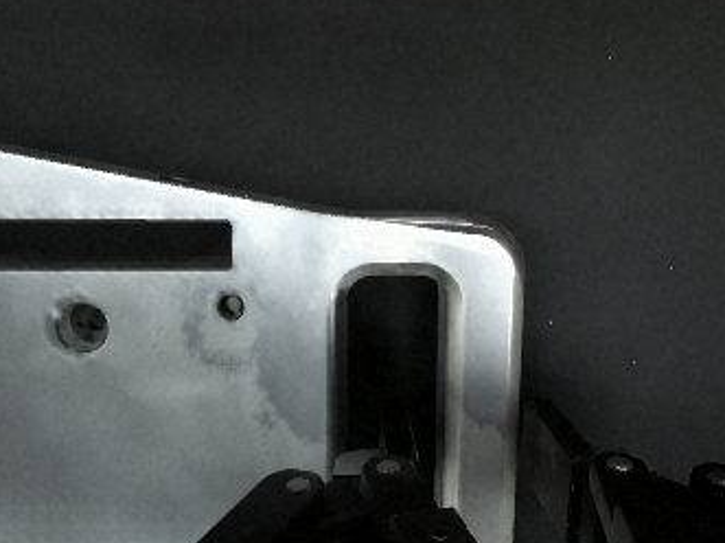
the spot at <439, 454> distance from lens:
17.2 centimetres
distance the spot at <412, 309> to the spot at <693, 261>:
8.4 centimetres
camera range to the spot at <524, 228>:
17.4 centimetres
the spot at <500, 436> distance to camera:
16.2 centimetres
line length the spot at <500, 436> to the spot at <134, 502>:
9.8 centimetres
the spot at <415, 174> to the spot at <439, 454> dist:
7.9 centimetres
